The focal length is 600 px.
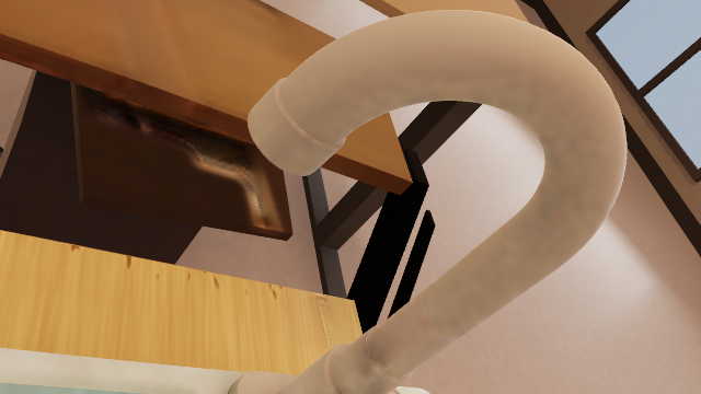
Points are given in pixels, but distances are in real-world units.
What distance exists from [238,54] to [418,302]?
0.904 ft

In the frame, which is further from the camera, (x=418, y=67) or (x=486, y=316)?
(x=486, y=316)

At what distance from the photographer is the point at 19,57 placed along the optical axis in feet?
1.008

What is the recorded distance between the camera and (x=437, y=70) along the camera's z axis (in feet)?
0.388

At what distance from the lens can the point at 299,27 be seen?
0.487 m

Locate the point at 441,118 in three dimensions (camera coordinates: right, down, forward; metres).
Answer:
(0.200, -0.171, 1.316)

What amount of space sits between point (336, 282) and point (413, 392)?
1.253m

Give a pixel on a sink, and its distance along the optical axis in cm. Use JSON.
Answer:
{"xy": [318, 114], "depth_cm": 12.5}

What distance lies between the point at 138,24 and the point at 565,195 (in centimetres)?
30.3

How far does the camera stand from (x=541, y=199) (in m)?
0.154

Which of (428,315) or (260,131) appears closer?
(260,131)

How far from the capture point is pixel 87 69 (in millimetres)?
320

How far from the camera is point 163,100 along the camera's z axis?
34.5 cm

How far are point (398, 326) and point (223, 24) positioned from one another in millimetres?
301

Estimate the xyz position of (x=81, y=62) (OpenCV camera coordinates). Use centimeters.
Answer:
(-14.2, -7.1, 31.7)

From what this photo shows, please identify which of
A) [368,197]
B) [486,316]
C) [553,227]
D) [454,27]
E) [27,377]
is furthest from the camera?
[368,197]

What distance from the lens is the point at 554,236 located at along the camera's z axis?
6.07 inches

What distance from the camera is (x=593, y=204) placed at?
0.145 m
